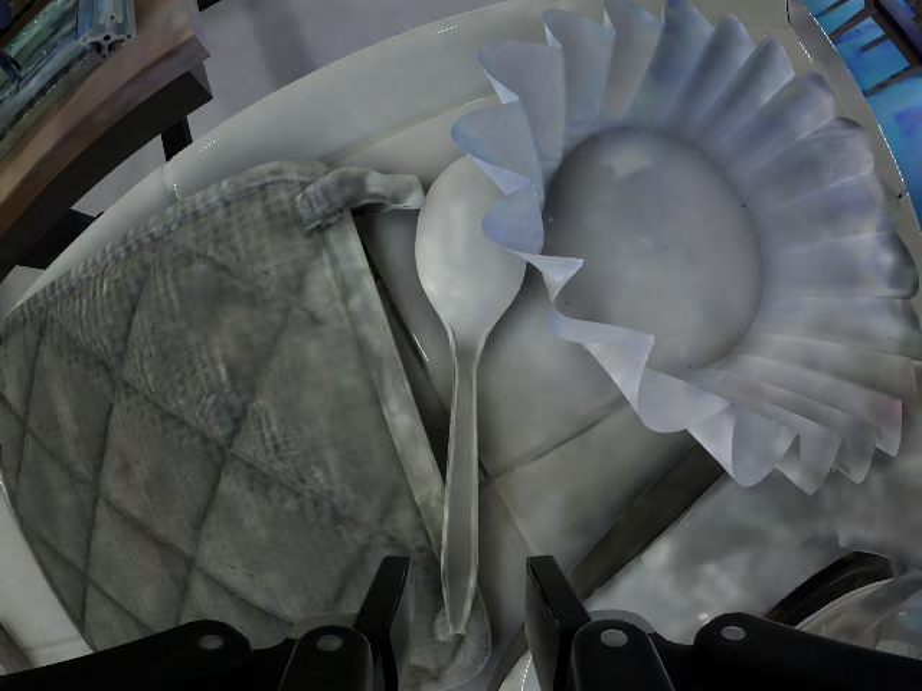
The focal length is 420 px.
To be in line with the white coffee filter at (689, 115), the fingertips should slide 8 centimeters to the right.
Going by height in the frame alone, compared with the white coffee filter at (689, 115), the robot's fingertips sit lower.
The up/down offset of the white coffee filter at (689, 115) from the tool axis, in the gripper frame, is 14 centimeters up.
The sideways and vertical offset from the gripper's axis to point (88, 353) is 13 centimeters to the left and 6 centimeters up.
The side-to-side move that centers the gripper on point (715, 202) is 9 centimeters to the right.
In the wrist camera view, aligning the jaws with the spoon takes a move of 0 centimeters to the left and 8 centimeters up.
